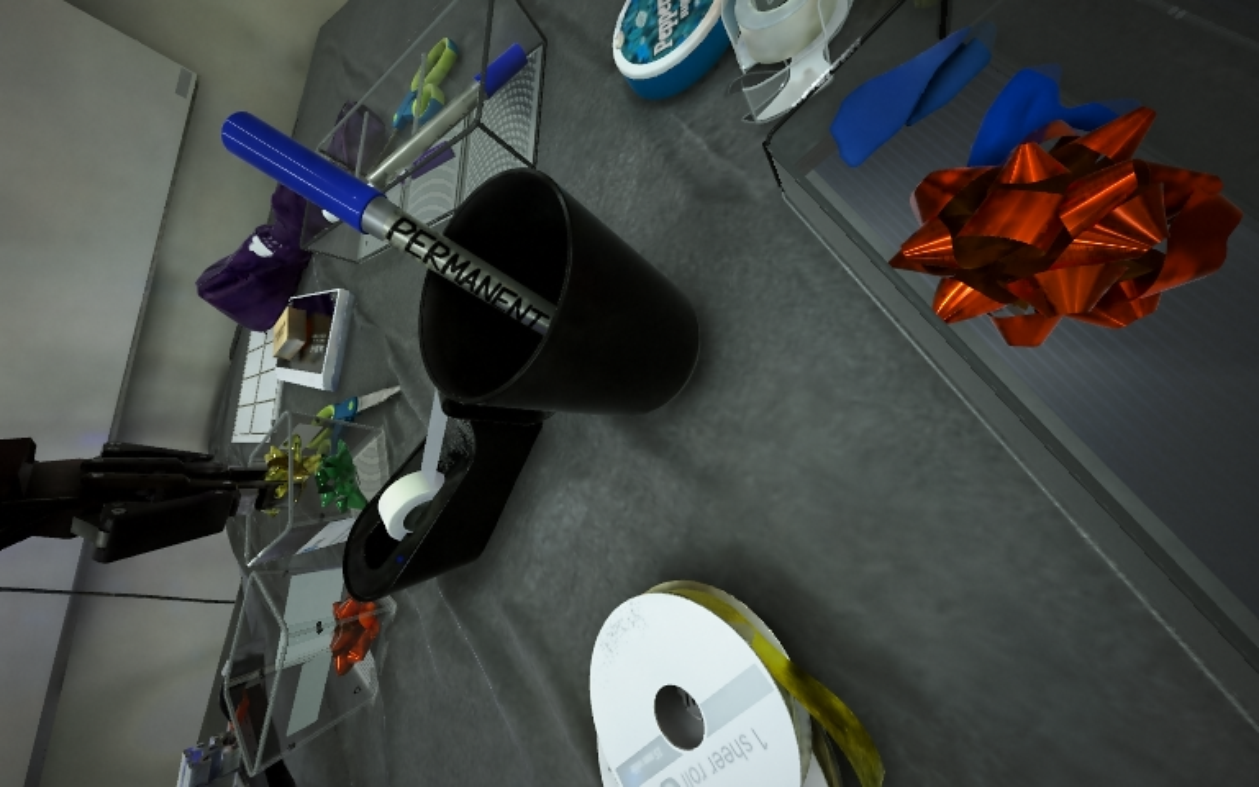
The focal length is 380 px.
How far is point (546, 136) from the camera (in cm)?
29.8
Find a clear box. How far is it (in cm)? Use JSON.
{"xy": [325, 640], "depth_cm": 27.2}
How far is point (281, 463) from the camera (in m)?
0.329
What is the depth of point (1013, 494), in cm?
12.8
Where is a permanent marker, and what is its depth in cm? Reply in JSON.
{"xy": [438, 254], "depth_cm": 14.2}
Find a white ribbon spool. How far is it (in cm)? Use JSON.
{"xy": [640, 677], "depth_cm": 14.8}
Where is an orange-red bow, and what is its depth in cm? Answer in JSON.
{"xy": [1054, 215], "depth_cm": 10.4}
